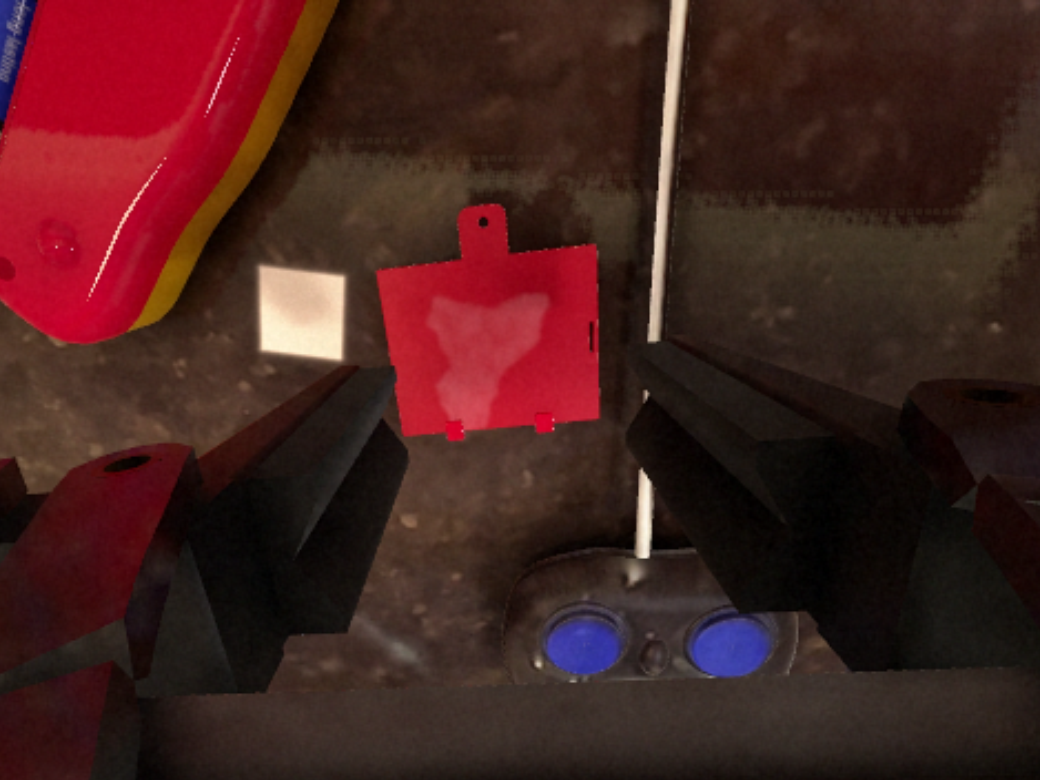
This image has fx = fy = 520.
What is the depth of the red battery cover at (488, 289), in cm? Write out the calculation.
True size ≈ 5.9 cm
Endpoints: (481, 206), (502, 427)
Size in pixels = √((502 − 481)² + (427 − 206)²) = 222 px
Distance from the camera = focal length × true size ÷ size in pixels = 520 × 5.9 ÷ 222 = 13.8 cm
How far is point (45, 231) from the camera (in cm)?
11.0
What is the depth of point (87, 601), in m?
0.028
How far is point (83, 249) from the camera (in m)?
0.112
